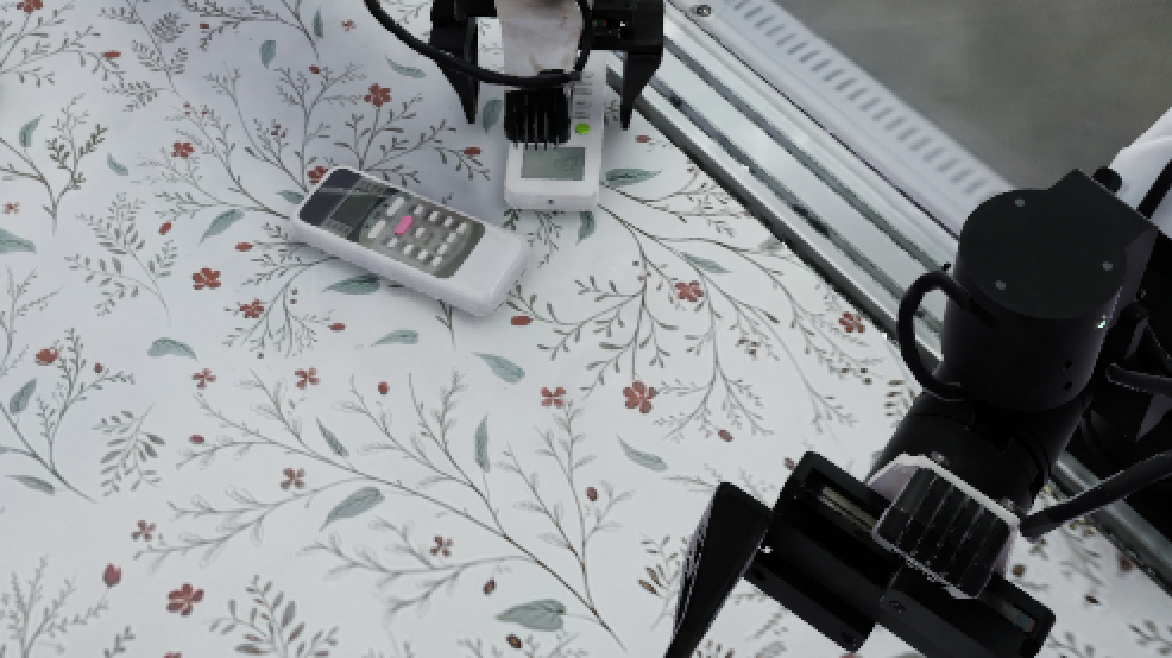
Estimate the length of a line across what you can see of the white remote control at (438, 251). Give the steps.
Actual size ≈ 13.6 cm
Endpoints: (305, 197), (515, 282)
Size in the image = sqrt((515 - 305)^2 + (282 - 197)^2) = 227 px
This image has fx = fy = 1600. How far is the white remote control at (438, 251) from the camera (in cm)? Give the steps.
Depth = focal length * actual size / size in the image = 1600 * 13.6 / 227 = 95.9 cm
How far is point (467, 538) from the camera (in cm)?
79.9
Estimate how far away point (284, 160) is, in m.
0.970
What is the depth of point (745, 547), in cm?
54.8
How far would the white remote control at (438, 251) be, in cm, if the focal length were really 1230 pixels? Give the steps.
Depth = focal length * actual size / size in the image = 1230 * 13.6 / 227 = 73.7 cm
